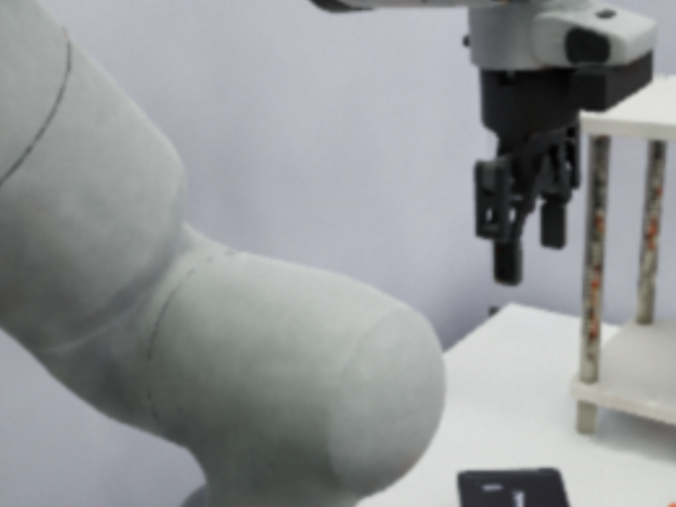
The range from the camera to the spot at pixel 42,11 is 14 in.
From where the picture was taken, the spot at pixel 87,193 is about 14 in away.
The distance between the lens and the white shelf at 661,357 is 40 in.
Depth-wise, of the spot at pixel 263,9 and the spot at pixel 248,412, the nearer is the spot at pixel 248,412.
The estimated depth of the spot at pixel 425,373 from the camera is 17 in.
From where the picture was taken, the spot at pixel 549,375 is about 45 in away.
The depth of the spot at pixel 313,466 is 16 in.
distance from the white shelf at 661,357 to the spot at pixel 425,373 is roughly 27 in
